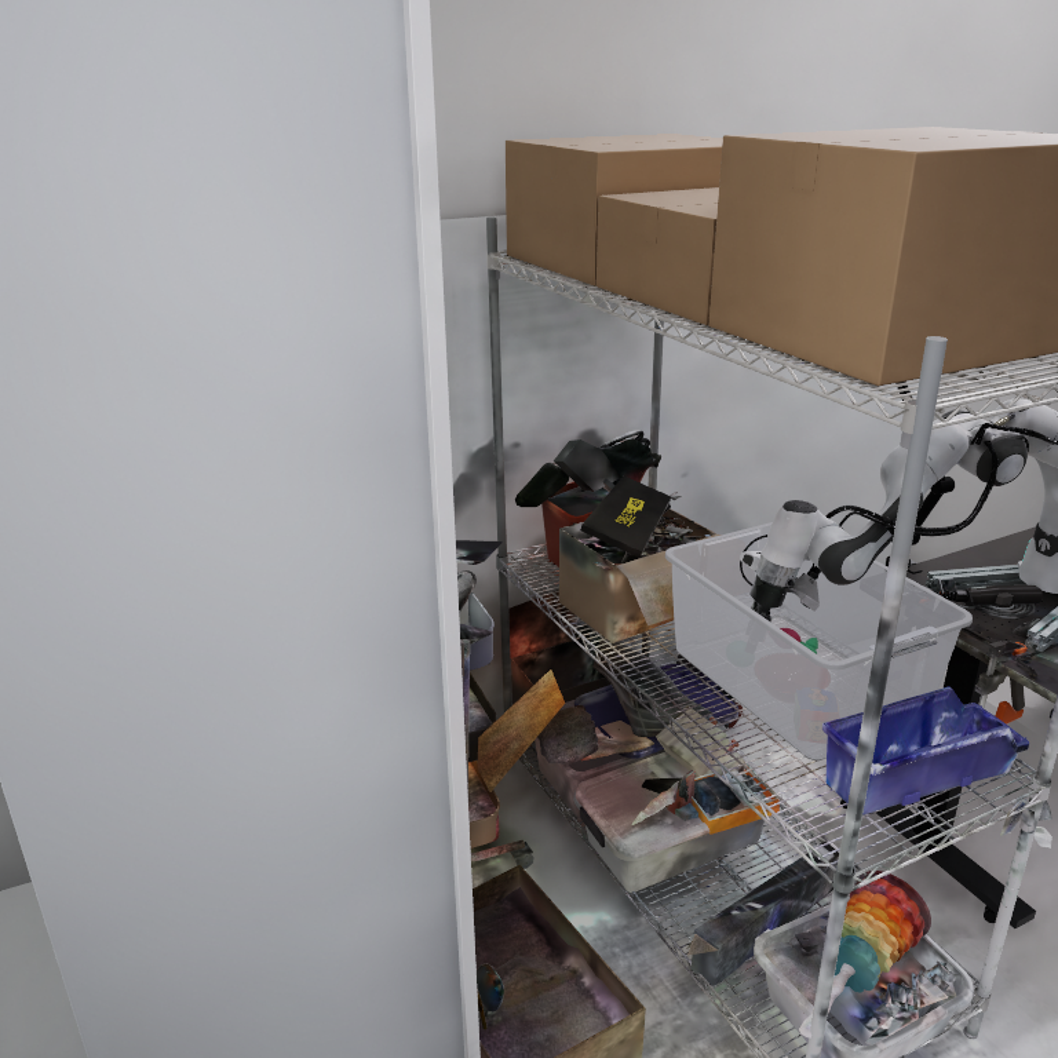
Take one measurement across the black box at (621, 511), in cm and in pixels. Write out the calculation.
Real span ≈ 14.8 cm
Endpoints: (601, 501), (655, 528)
Span in pixels = sqrt((655 - 601)^2 + (528 - 501)^2) = 60 px
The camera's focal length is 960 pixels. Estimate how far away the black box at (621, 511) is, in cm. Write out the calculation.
Depth = focal length * real span / span in pixels = 960 * 14.8 / 60 = 236.8 cm
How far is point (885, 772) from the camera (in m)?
1.69
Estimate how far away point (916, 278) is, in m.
1.31
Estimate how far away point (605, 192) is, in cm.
192.1
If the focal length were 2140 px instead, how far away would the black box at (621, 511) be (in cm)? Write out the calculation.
Depth = focal length * real span / span in pixels = 2140 * 14.8 / 60 = 527.9 cm
